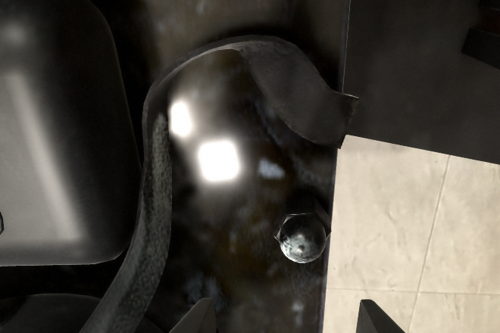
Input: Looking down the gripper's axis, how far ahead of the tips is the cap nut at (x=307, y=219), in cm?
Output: That'd be 4.2 cm.
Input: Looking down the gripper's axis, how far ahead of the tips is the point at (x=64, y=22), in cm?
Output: That'd be 2.7 cm.
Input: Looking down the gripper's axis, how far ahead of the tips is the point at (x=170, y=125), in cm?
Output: That'd be 5.9 cm.
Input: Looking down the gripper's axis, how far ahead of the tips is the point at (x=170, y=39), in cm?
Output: That'd be 5.9 cm.
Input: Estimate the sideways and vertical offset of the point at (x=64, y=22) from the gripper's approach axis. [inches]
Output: Shift 2.1 in left and 2.7 in up.
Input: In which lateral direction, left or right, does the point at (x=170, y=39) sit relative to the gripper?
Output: Looks like left.
